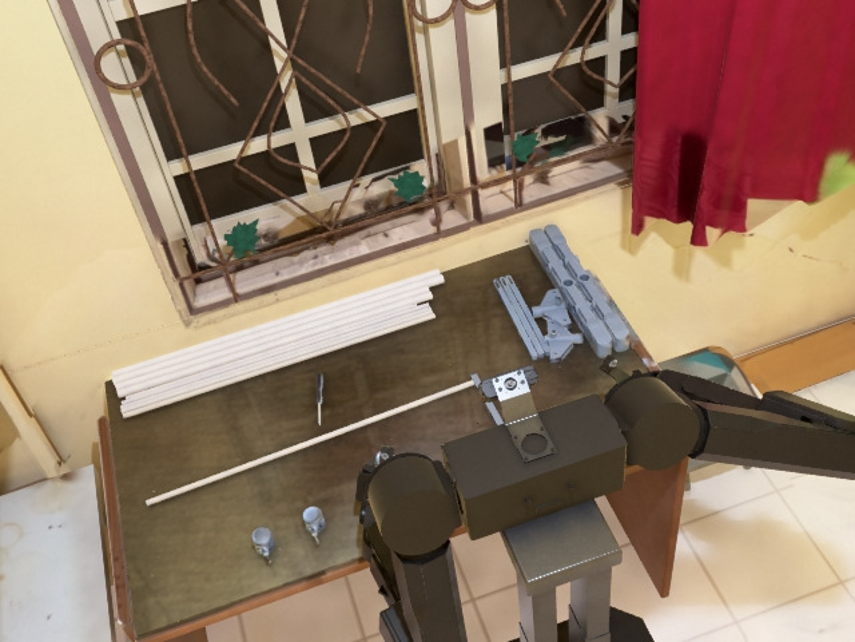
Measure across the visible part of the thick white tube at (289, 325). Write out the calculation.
Actual span ≈ 84.2 cm
Opposite edges: (112, 380), (443, 278)
Span in the image = √((443 - 112)² + (380 - 278)²) = 346 px
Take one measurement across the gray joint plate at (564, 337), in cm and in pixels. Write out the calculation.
Actual span ≈ 8.6 cm
Opposite edges: (545, 341), (582, 341)
Span in the image = 582 - 545 = 37 px
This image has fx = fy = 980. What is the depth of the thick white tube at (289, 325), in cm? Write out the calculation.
Distance from the camera = focal length × actual span / span in the image = 980 × 84.2 / 346 = 238.5 cm
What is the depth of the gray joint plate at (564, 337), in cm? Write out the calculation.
Distance from the camera = focal length × actual span / span in the image = 980 × 8.6 / 37 = 227.8 cm
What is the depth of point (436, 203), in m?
2.365
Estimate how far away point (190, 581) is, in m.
1.976
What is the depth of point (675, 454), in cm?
154.3
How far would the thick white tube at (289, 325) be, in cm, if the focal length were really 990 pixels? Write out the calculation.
Distance from the camera = focal length × actual span / span in the image = 990 × 84.2 / 346 = 240.9 cm
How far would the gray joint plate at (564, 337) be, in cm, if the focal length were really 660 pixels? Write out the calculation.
Distance from the camera = focal length × actual span / span in the image = 660 × 8.6 / 37 = 153.4 cm
